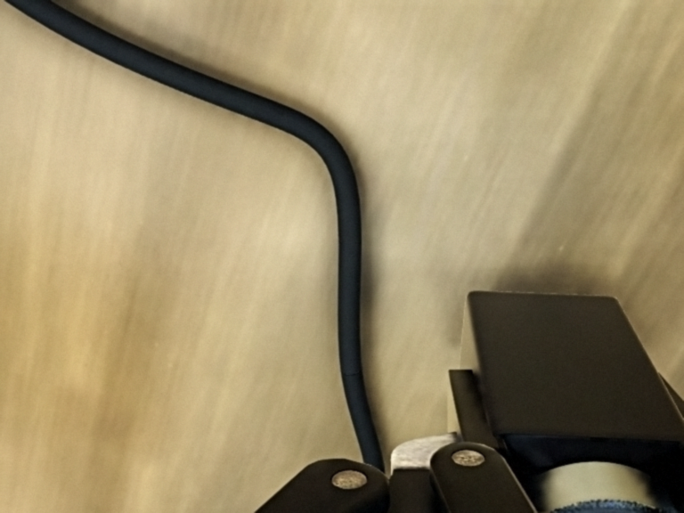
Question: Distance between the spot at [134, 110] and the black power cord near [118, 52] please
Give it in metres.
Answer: about 0.016m

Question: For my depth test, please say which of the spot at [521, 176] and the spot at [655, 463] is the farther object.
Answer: the spot at [521, 176]

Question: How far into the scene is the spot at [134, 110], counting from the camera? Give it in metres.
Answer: about 0.181m

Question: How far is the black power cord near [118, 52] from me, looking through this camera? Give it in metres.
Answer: about 0.169m

